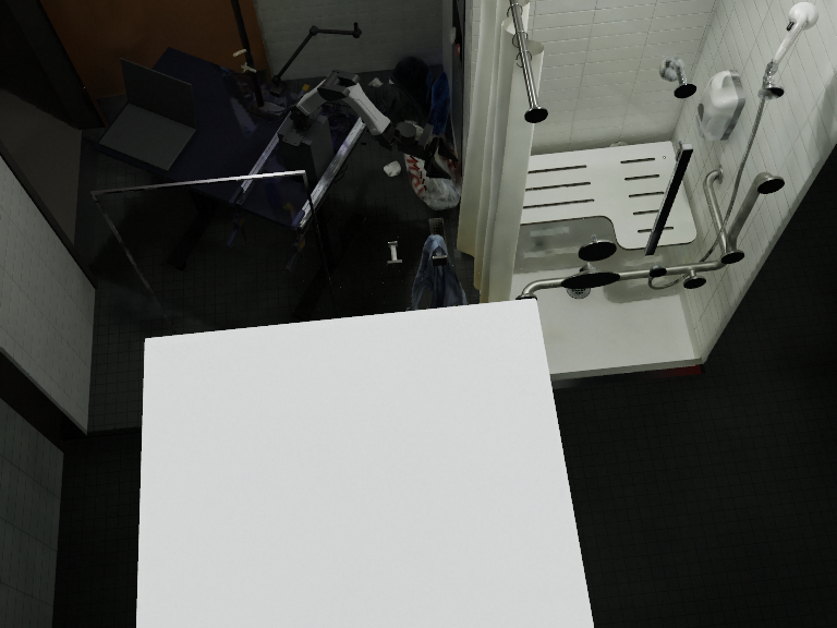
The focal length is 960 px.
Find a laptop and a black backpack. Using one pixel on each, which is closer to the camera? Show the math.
Laptop: pixel (143, 119), depth: about 389.3 cm
Black backpack: pixel (411, 70), depth: about 496.4 cm
Depths: 389.3 < 496.4
Closer to the camera: laptop
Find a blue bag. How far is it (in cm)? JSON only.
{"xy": [443, 96], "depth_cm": 482.3}
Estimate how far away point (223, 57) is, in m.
4.757
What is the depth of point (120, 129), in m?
3.874
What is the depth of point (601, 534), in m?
4.044
